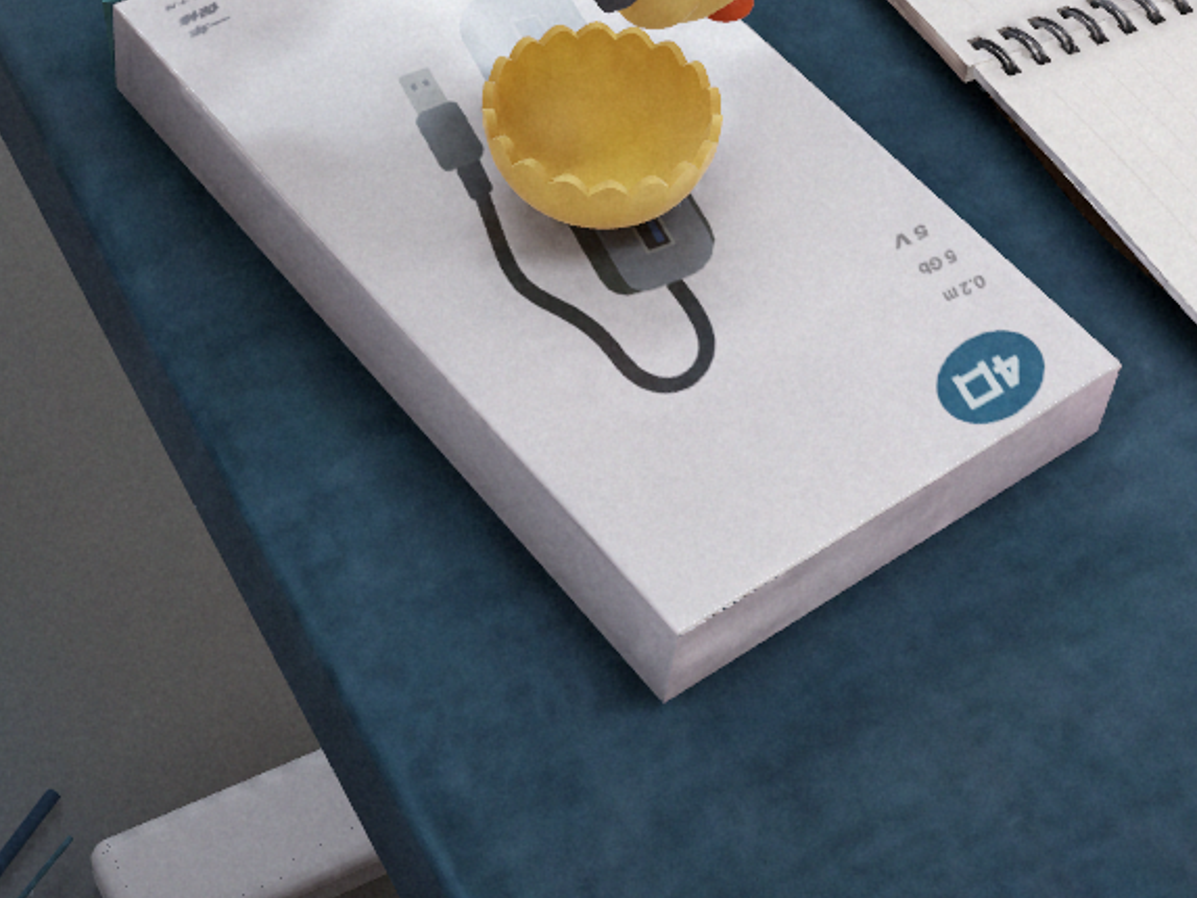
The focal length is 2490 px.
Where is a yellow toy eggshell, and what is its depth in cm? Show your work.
Pixel: (588, 134)
Edges: (482, 125), (722, 125)
Size in pixels = 722 - 482 = 240 px
Real size: about 4.6 cm
Depth = focal length * real size / size in pixels = 2490 * 4.6 / 240 = 47.7 cm
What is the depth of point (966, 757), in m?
0.44
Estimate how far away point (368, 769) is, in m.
0.43
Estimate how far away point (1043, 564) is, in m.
0.47
